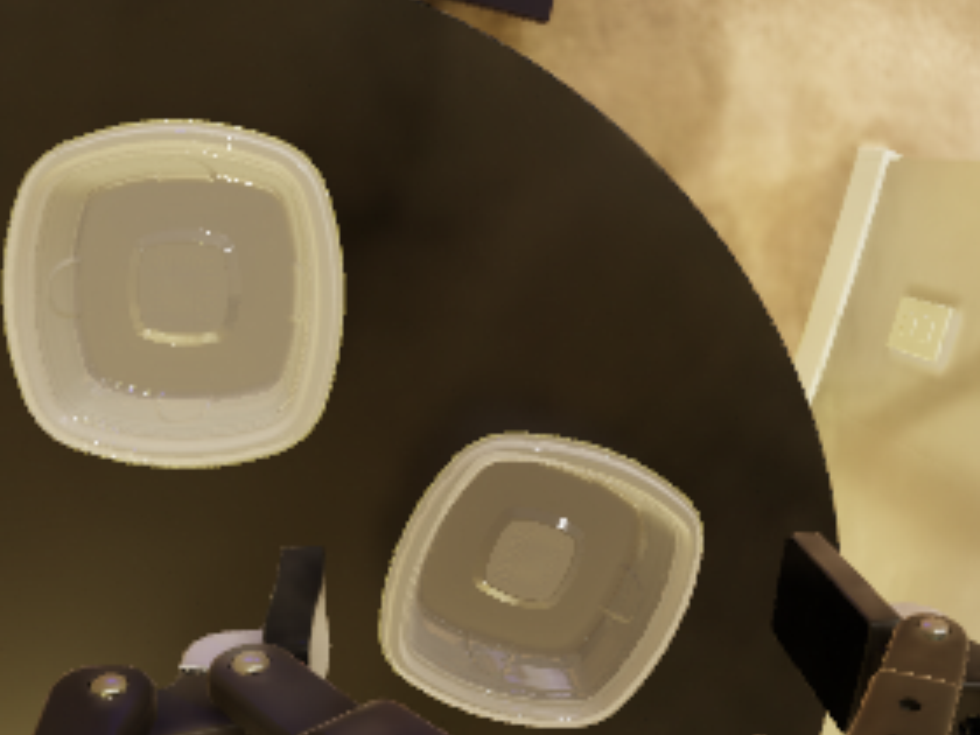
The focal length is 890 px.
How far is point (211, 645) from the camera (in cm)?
12.7
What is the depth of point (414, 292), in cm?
49.4
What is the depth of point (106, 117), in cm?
45.6
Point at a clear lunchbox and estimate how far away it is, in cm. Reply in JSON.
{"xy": [85, 229], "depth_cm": 46.5}
